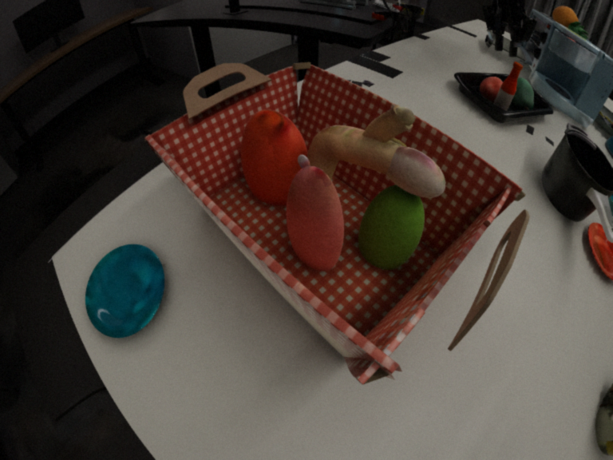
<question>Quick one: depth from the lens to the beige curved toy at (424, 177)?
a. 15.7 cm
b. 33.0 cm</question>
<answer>a.</answer>
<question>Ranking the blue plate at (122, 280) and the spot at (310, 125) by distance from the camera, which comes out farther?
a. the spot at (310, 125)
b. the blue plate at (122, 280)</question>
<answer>a.</answer>
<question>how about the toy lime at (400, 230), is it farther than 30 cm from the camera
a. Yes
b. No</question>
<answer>b.</answer>
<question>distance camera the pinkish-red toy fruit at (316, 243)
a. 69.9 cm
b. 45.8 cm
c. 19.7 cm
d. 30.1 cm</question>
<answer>c.</answer>
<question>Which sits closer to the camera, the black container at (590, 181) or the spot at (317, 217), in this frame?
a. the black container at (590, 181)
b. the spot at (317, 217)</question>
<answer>b.</answer>
